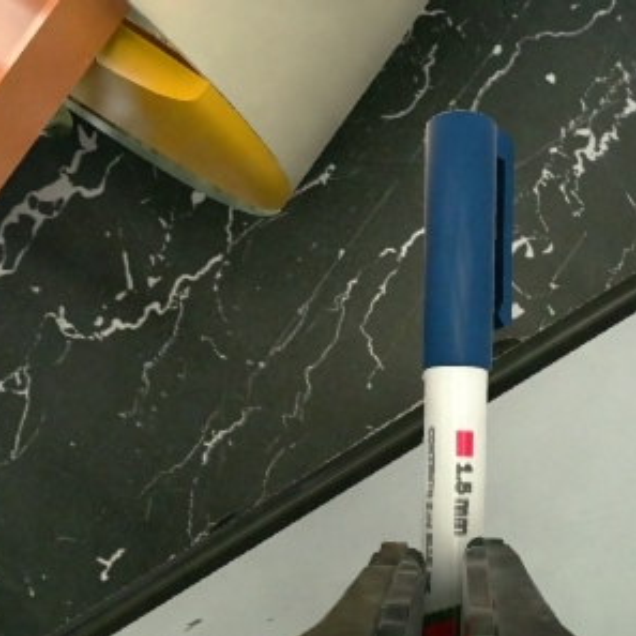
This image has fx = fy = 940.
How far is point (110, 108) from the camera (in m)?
0.287
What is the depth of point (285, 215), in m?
0.412
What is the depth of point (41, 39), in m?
0.208
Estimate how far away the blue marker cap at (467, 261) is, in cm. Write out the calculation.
Actual size ≈ 4.0 cm
Edges: (466, 365), (470, 111)
Apparent size = √((470 − 466)² + (365 − 111)²) = 254 px
Distance = focal length × actual size / apparent size = 940 × 4.0 / 254 = 14.8 cm
